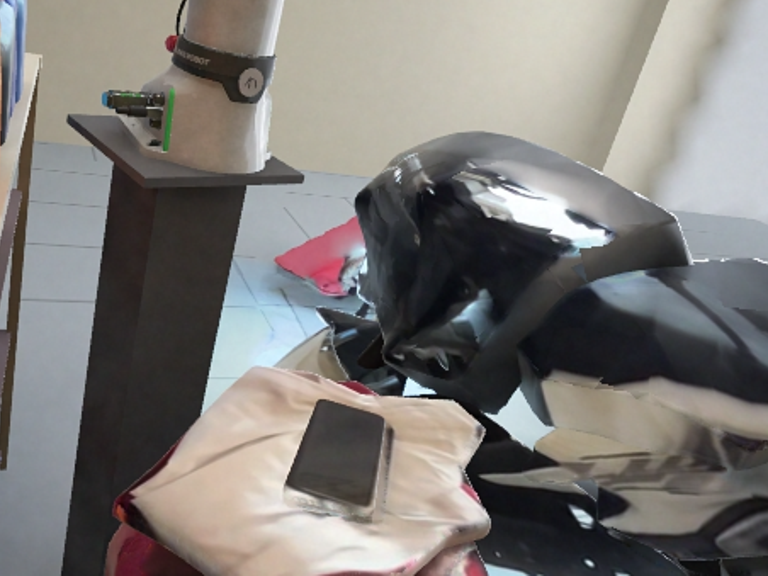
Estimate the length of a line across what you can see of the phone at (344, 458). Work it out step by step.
True size ≈ 7.7 cm
Edge pixels: (299, 447), (379, 467)
Size in the image = √((379 - 299)² + (467 - 447)²) = 82 px
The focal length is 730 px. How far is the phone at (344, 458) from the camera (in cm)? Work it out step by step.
Distance = focal length × true size / size in the image = 730 × 7.7 / 82 = 68.5 cm
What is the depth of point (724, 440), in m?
1.319
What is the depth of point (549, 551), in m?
1.494
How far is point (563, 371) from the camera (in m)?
1.366
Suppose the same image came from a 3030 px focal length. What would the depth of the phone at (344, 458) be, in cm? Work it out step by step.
Distance = focal length × true size / size in the image = 3030 × 7.7 / 82 = 284.5 cm
